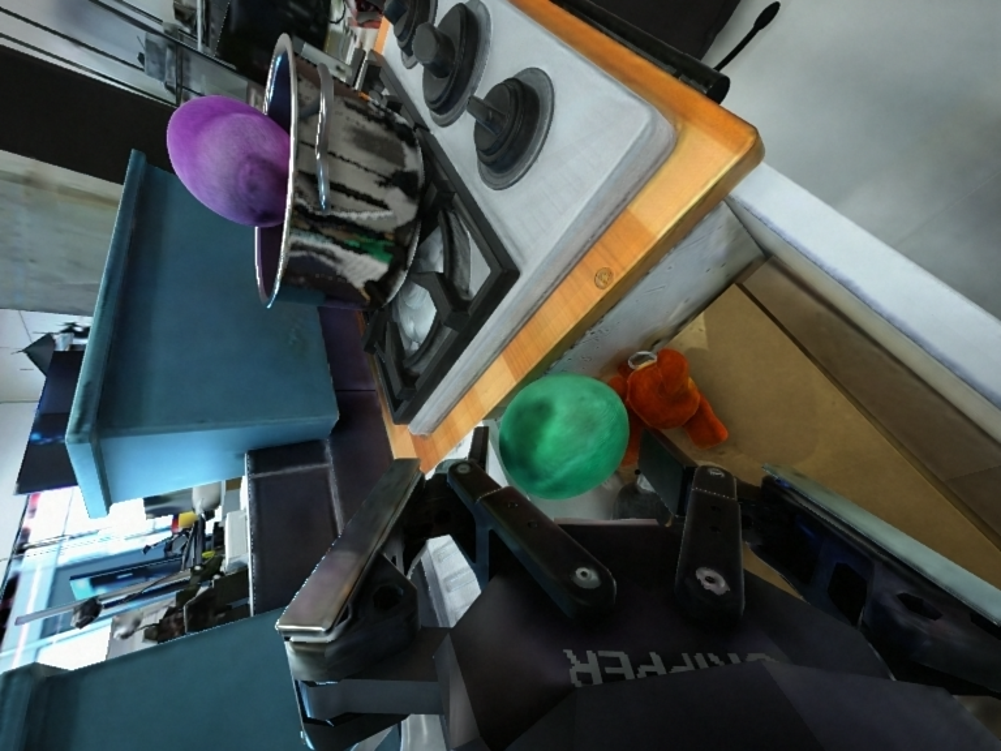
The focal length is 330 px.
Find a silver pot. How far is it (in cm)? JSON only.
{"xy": [333, 131], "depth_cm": 14.2}
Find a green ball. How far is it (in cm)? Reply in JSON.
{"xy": [551, 442], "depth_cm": 13.6}
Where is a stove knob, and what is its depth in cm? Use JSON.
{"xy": [519, 121], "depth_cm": 14.1}
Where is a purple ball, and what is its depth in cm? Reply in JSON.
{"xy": [249, 171], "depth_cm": 17.0}
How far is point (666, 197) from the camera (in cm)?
12.0
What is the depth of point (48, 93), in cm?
24.4
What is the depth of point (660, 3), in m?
0.54
